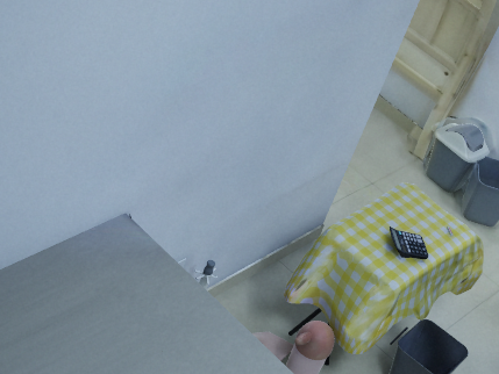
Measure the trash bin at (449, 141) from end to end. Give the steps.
Physical span ≈ 25.7 cm
Edge pixels: (446, 124), (487, 156)
Apparent span = √((487 - 446)² + (156 - 124)²) = 52 px
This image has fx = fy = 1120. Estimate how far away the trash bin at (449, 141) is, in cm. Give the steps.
Distance from the camera = focal length · physical span / apparent span = 1120 · 25.7 / 52 = 553.5 cm
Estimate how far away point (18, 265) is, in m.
3.145
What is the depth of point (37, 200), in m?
3.040
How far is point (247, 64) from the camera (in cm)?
344.8
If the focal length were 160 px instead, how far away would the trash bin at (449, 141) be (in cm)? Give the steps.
Distance from the camera = focal length · physical span / apparent span = 160 · 25.7 / 52 = 79.1 cm
